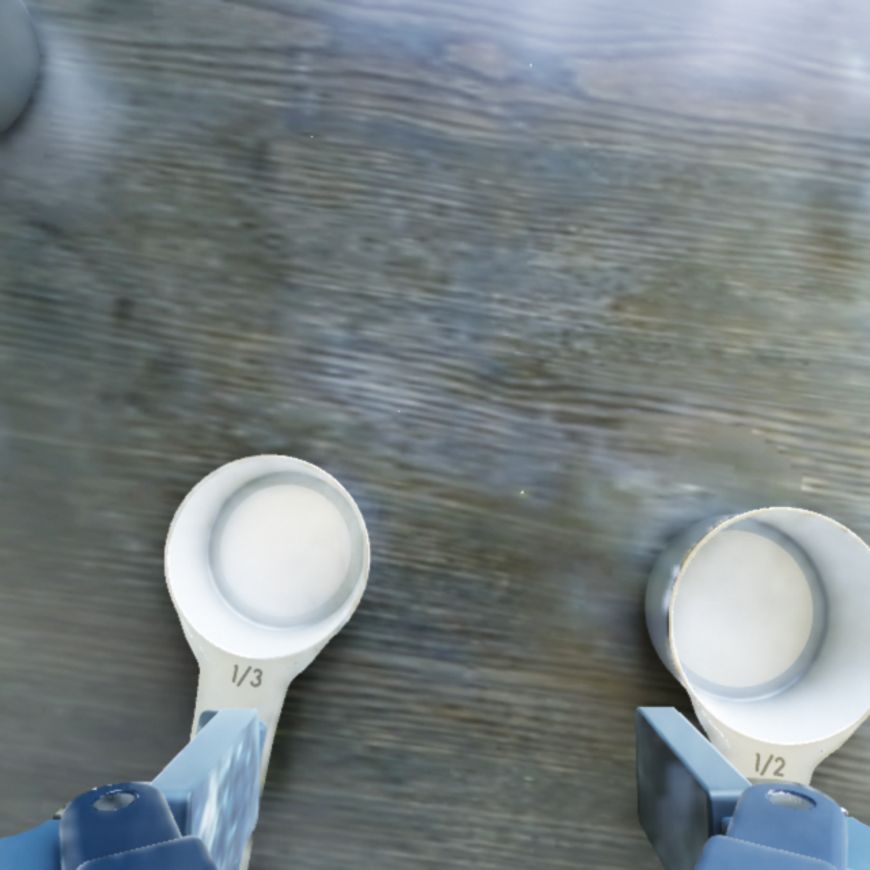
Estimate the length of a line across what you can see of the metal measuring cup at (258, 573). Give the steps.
Real size ~ 8.4 cm
Edges: (195, 706), (312, 464)
Apparent size = sqrt((312 - 195)**2 + (706 - 464)**2) = 269 px
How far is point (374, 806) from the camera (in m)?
0.236
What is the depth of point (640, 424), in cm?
24.9
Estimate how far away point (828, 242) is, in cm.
25.6
